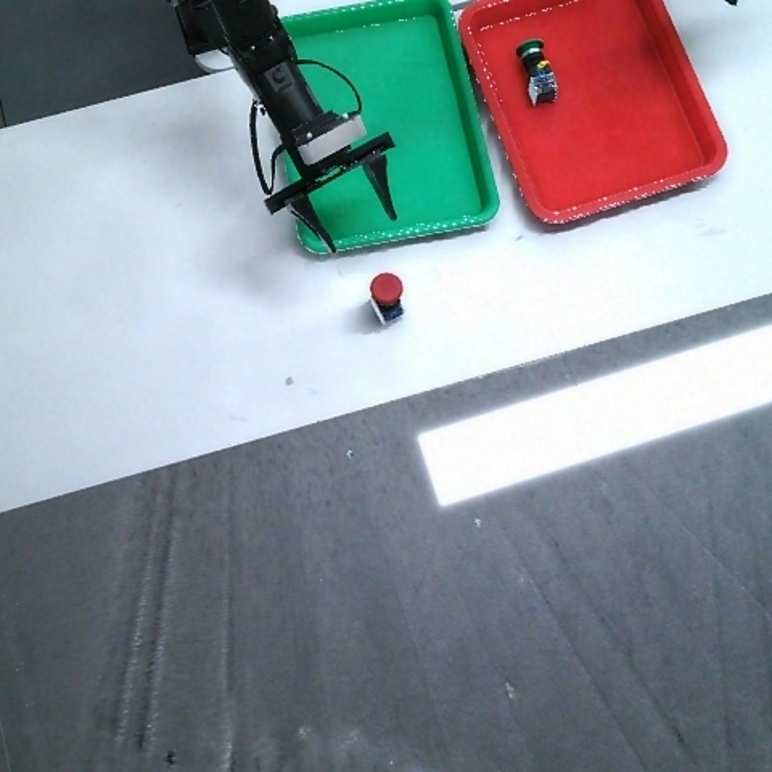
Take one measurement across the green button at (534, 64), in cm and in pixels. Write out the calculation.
Real size ≈ 8.1 cm
Edge pixels: (526, 40), (547, 100)
Apparent size = √((547 - 526)² + (100 - 40)²) = 64 px
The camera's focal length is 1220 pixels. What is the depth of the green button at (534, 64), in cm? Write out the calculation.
Distance from the camera = focal length · real size / apparent size = 1220 · 8.1 / 64 = 154.4 cm
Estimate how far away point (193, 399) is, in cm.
143.0
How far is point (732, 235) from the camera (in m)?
1.49
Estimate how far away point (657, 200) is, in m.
1.50
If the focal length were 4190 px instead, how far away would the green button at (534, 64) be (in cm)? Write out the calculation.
Distance from the camera = focal length · real size / apparent size = 4190 · 8.1 / 64 = 530.3 cm
